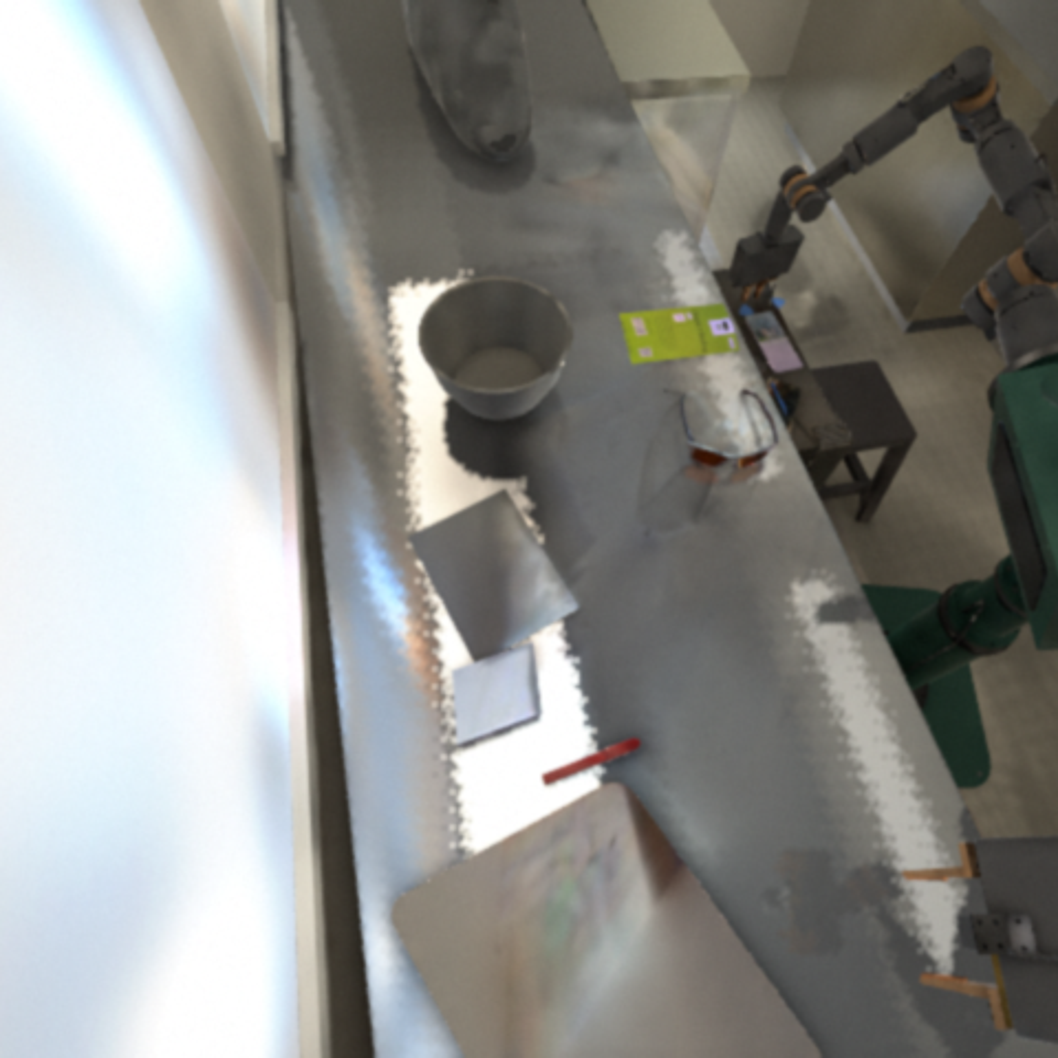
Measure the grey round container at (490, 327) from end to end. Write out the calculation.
Physical size: about 22.7 cm
Edge pixels: (445, 392), (546, 291)
Size in the image = sqrt((546 - 445)^2 + (392 - 291)^2) = 143 px
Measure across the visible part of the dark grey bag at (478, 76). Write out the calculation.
Physical size: about 19.9 cm
Edge pixels: (430, 84), (528, 68)
Size in the image = sqrt((528 - 430)^2 + (84 - 68)^2) = 99 px
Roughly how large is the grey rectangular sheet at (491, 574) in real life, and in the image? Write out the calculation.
Physical size: about 15.9 cm
Edge pixels: (441, 601), (542, 548)
Size in the image = sqrt((542 - 441)^2 + (601 - 548)^2) = 114 px
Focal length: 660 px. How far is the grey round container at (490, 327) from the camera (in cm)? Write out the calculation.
Depth = focal length * physical size / size in the image = 660 * 22.7 / 143 = 104.8 cm
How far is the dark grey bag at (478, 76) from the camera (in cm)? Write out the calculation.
Depth = focal length * physical size / size in the image = 660 * 19.9 / 99 = 132.7 cm
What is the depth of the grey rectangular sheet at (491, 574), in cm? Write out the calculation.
Depth = focal length * physical size / size in the image = 660 * 15.9 / 114 = 92.1 cm
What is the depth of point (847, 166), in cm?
118.9
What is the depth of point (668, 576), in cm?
95.7
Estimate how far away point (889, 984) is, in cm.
74.8
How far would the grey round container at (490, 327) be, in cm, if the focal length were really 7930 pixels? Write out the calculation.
Depth = focal length * physical size / size in the image = 7930 * 22.7 / 143 = 1258.8 cm
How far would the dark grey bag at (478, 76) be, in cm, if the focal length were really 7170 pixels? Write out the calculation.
Depth = focal length * physical size / size in the image = 7170 * 19.9 / 99 = 1441.2 cm
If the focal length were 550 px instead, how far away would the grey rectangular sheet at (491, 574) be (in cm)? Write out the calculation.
Depth = focal length * physical size / size in the image = 550 * 15.9 / 114 = 76.7 cm
